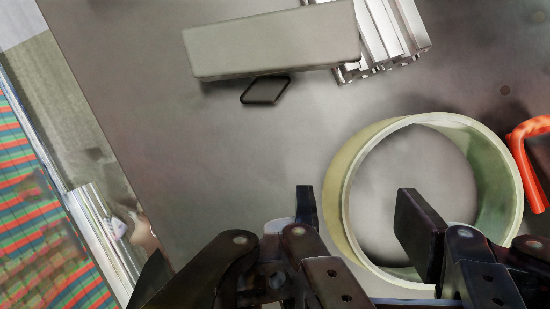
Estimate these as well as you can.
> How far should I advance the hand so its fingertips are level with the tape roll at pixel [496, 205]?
About 0.016 m.
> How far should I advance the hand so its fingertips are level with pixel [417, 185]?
About 0.029 m.
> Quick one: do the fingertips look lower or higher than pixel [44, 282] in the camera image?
In the camera image, the fingertips appear higher than pixel [44, 282].
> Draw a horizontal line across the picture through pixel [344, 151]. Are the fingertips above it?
Nope.
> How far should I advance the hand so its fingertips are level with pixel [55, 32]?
About 0.042 m.
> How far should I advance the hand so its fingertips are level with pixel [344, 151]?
About 0.025 m.
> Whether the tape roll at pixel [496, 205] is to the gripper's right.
yep
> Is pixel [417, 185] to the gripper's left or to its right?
Pretty sure it's right.
